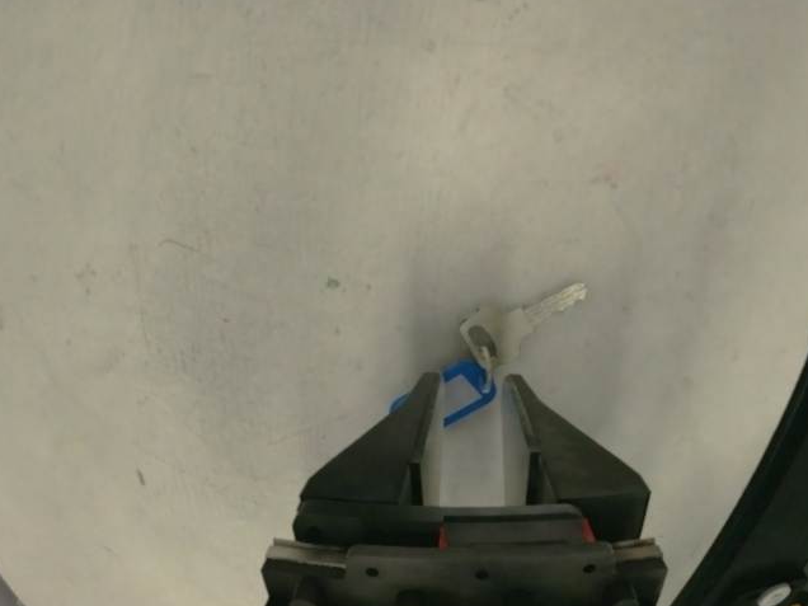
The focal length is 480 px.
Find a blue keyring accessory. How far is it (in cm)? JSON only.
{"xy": [460, 377], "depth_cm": 18.8}
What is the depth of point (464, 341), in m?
0.19
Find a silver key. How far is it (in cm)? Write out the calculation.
Location: (522, 324)
Edges: (470, 350), (583, 282)
Apparent size = √((583 - 470)² + (350 - 282)²) = 132 px
Physical size ≈ 5.0 cm
Depth = focal length × physical size / apparent size = 480 × 5.0 / 132 = 18.2 cm
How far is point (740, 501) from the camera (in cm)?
24.1
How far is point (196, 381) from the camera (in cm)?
19.7
